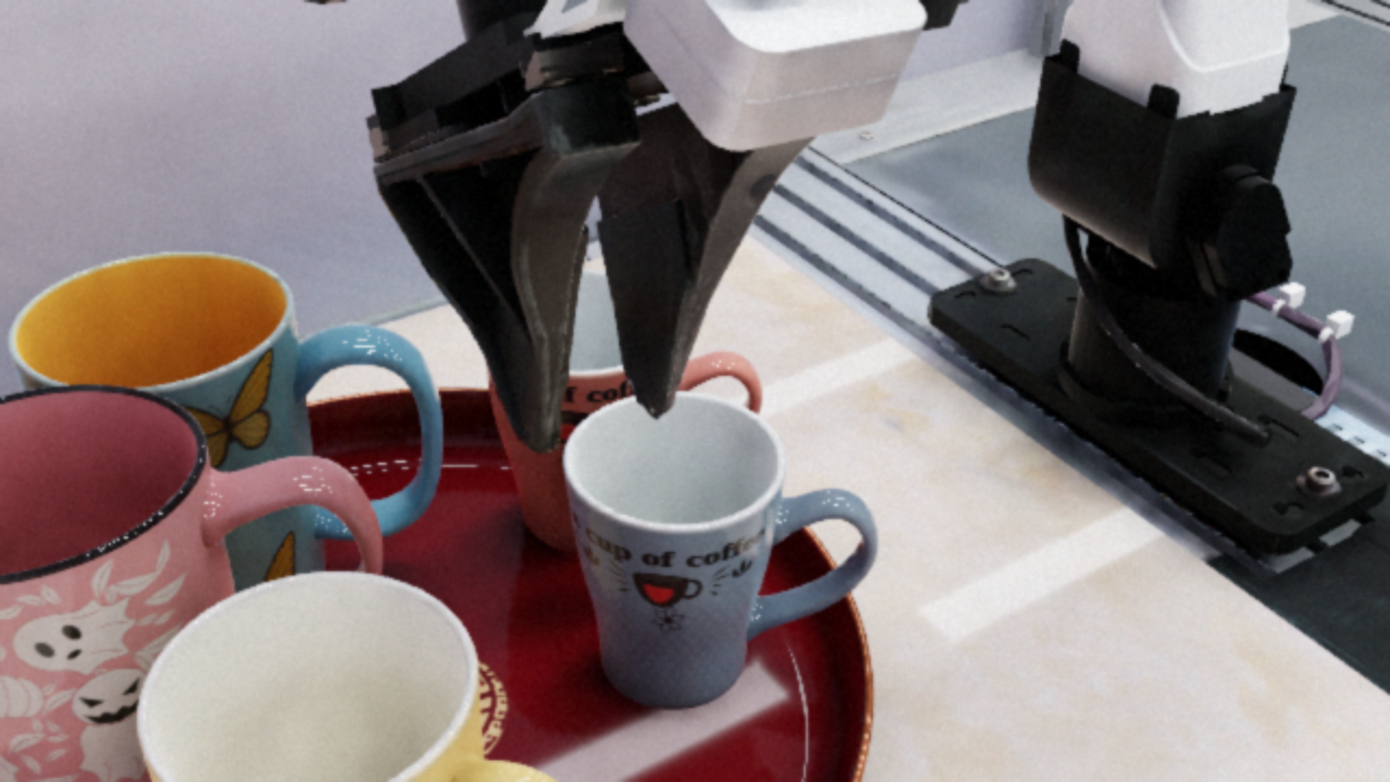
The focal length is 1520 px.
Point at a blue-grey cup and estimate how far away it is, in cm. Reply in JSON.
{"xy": [665, 589], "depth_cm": 45.9}
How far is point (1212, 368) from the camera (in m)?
0.60
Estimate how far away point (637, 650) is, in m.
0.48
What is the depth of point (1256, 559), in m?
0.58
